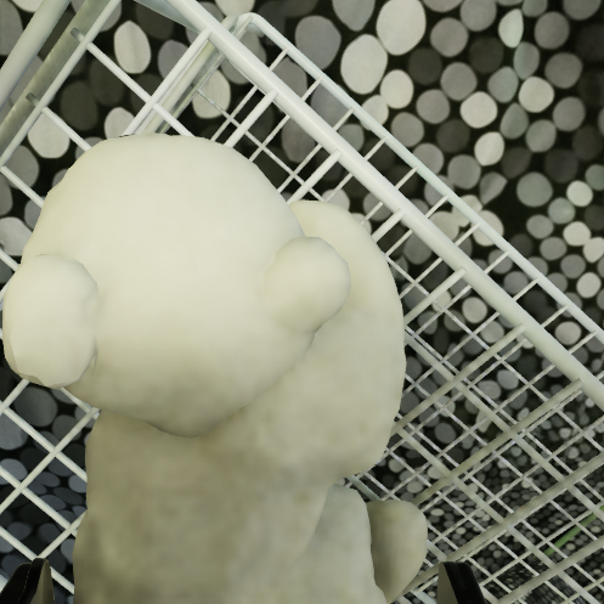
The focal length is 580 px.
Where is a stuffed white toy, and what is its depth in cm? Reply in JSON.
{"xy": [299, 314], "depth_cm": 13.2}
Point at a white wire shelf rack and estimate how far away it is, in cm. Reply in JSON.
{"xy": [238, 30], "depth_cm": 35.3}
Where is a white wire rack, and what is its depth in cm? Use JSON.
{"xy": [68, 49], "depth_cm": 18.6}
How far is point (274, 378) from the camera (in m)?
0.137
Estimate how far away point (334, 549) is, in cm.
16.7
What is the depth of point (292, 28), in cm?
49.6
